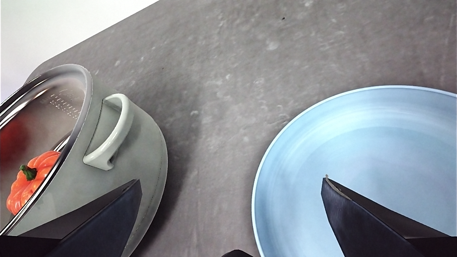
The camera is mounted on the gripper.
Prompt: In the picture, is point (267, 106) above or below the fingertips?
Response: Above

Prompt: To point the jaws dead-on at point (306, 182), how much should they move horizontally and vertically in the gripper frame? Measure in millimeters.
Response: Right: 70 mm and down: 53 mm

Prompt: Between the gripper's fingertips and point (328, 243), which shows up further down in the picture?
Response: Point (328, 243)

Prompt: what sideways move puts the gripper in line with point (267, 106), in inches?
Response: Right: 1.8 in

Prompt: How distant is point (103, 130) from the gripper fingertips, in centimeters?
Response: 15.5 cm

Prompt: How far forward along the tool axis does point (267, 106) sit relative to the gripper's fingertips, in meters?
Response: 0.189 m

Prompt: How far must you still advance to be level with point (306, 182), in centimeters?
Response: 9.4 cm

